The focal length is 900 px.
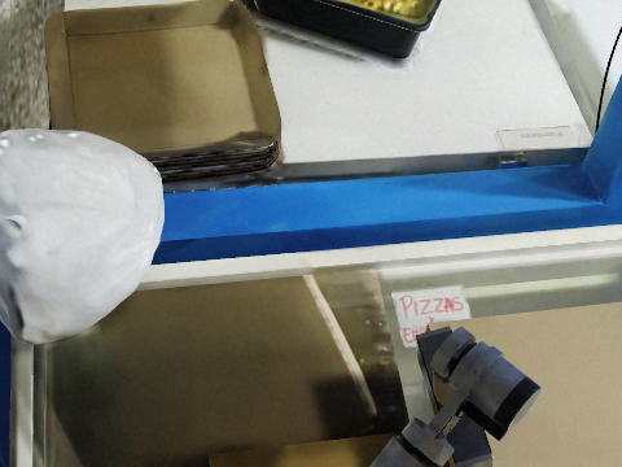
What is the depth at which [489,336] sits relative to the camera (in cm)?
121.8

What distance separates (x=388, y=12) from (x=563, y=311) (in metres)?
0.74

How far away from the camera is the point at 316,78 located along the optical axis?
1.68 metres

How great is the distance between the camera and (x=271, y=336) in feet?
4.48

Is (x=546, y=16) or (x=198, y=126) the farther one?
(x=546, y=16)

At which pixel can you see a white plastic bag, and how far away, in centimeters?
(18, 212), 121.7 centimeters

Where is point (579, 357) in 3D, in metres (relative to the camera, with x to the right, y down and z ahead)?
(0.369, 0.170, 1.215)

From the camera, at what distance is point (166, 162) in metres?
1.45

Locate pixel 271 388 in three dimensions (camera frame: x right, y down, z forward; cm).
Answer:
(-5.8, 22.7, 132.0)

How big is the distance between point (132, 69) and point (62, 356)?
54.8cm

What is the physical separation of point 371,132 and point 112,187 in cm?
51.4

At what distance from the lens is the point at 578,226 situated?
1.53 meters

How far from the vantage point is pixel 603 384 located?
1196 mm

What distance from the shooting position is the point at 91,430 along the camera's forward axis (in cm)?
126.5

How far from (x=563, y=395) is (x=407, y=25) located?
0.76 meters

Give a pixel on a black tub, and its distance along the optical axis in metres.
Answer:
(345, 20), 1.700 metres

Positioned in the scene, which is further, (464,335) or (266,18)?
(266,18)

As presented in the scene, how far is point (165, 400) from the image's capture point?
1.30 m

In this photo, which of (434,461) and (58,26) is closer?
(434,461)
